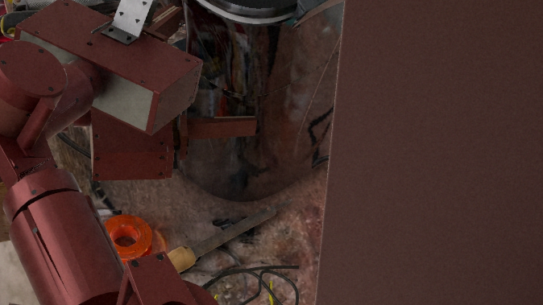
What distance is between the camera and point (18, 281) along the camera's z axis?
9.312 feet

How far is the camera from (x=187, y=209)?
192.6cm

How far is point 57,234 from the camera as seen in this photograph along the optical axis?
1.399 meters

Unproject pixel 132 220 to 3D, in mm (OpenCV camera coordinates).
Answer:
(-133, 65, 1893)

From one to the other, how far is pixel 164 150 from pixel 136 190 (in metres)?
0.156

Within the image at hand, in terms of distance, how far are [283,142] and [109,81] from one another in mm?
314

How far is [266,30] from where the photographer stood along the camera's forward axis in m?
1.733

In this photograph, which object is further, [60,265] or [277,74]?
[277,74]

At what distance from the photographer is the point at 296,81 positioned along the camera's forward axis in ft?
6.015

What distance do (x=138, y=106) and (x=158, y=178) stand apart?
0.710 feet

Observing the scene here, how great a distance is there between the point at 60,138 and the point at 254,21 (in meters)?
0.325

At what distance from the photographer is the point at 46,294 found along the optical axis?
54.70 inches

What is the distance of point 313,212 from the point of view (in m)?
1.929

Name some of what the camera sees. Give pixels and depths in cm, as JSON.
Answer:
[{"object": "soldering iron", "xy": [181, 254], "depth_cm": 186.5}]

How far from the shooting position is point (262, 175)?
75.19 inches

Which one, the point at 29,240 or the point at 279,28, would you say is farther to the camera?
the point at 279,28

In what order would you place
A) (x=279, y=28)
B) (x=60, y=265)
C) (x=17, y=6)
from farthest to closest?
(x=17, y=6), (x=279, y=28), (x=60, y=265)

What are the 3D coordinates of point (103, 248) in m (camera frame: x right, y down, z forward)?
(-0.119, 0.068, 1.402)
